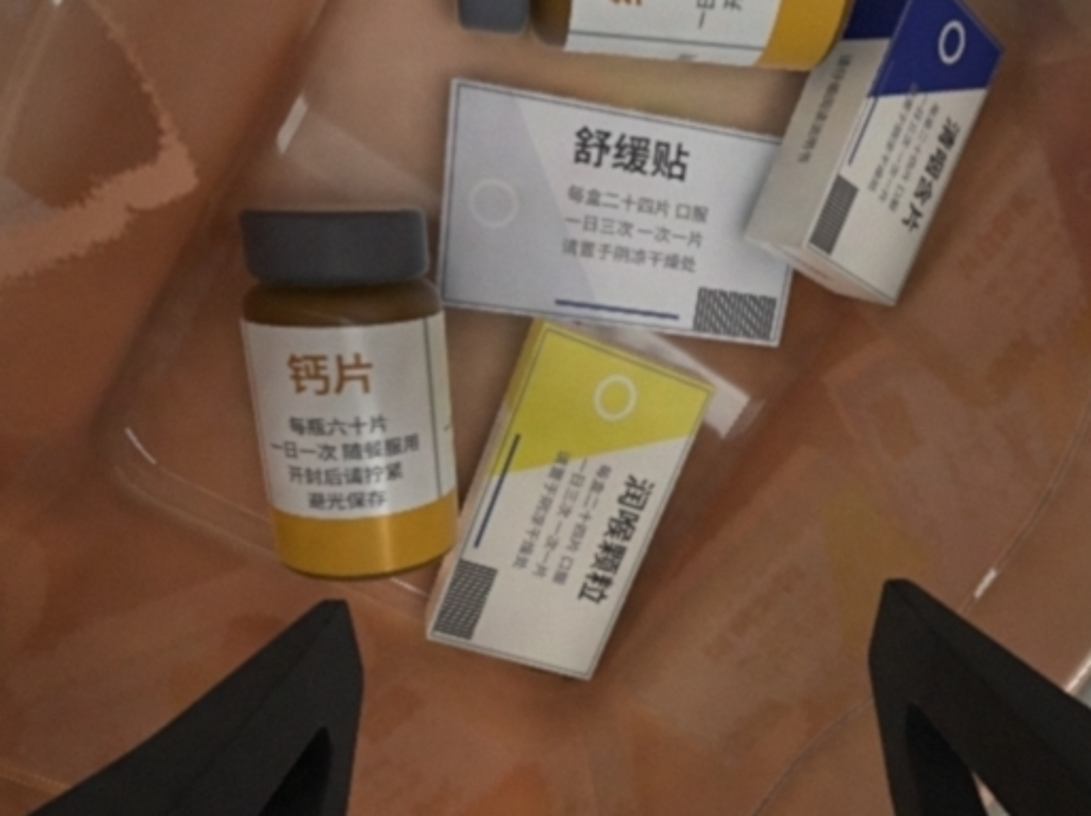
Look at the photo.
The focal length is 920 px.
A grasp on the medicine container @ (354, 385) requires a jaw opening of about 51mm.
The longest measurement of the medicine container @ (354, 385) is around 81mm.
